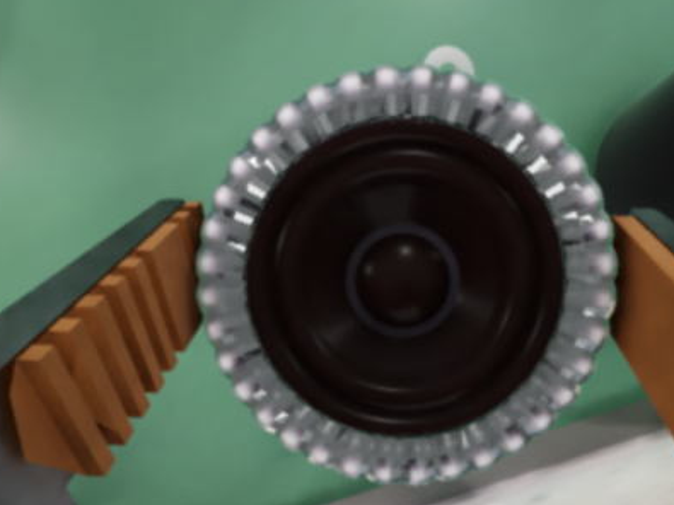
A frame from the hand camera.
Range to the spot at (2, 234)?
I'd say 193 mm.
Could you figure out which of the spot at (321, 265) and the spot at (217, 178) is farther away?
It would be the spot at (217, 178).
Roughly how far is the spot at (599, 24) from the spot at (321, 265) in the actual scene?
159 mm
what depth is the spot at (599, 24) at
Approximately 162 mm.
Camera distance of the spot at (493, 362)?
The spot at (493, 362) sits about 59 mm away.
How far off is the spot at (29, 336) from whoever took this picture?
It's about 43 mm away.
